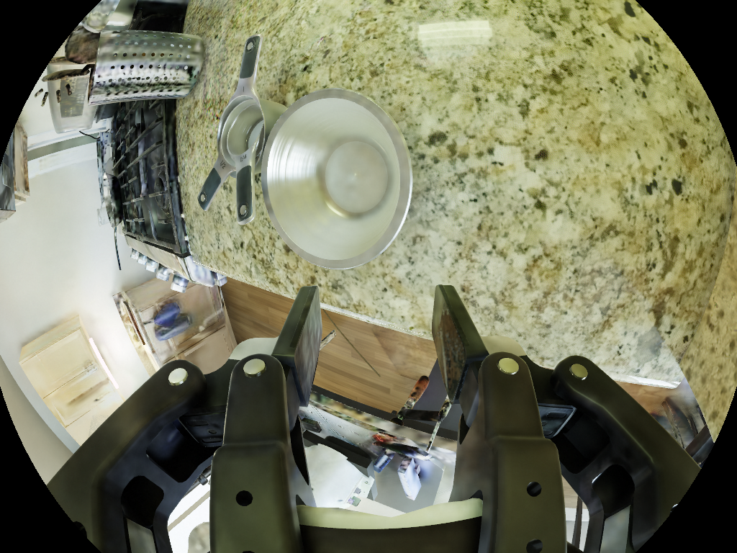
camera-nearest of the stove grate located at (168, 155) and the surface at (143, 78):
the surface at (143, 78)
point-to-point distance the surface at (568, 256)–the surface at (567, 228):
21 mm
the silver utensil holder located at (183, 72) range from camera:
246 mm
